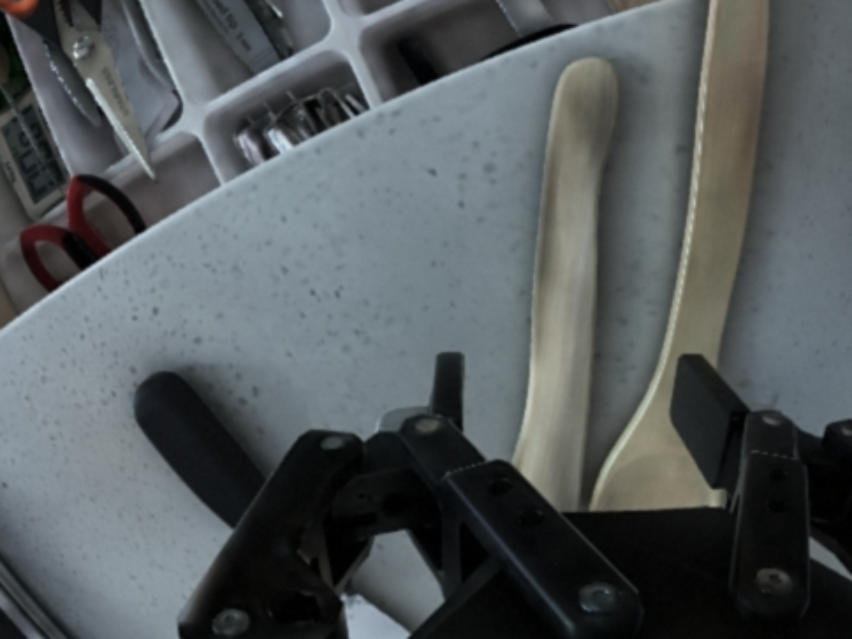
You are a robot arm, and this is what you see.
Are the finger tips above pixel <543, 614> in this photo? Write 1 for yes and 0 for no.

1.

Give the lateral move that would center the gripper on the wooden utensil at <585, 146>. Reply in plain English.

The side-to-side move that centers the gripper on the wooden utensil at <585, 146> is 1.0 cm right.

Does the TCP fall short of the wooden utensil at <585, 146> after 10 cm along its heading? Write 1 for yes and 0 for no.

0

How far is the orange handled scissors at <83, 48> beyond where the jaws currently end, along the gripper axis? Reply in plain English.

The approach-axis offset between the TCP and the orange handled scissors at <83, 48> is 15.9 cm.

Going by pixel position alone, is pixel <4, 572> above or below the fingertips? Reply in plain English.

In the 2D image, pixel <4, 572> is below the fingertips.

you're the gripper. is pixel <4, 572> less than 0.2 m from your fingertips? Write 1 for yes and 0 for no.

0

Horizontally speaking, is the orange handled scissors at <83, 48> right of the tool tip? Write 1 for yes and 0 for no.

0

